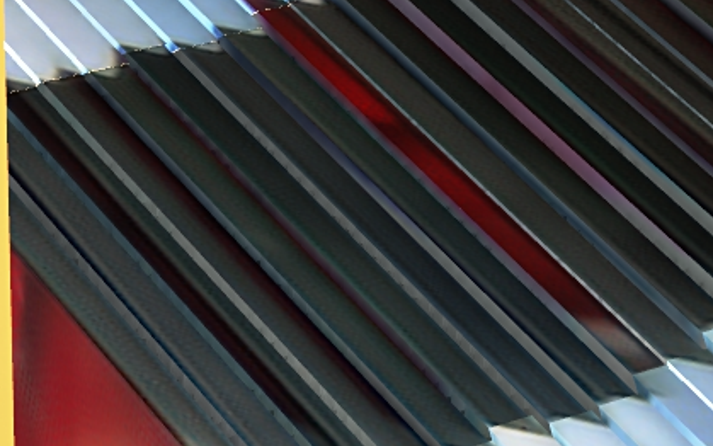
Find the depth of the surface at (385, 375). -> 1097 mm
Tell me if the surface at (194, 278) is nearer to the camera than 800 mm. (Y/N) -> N
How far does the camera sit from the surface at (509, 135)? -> 1195 mm
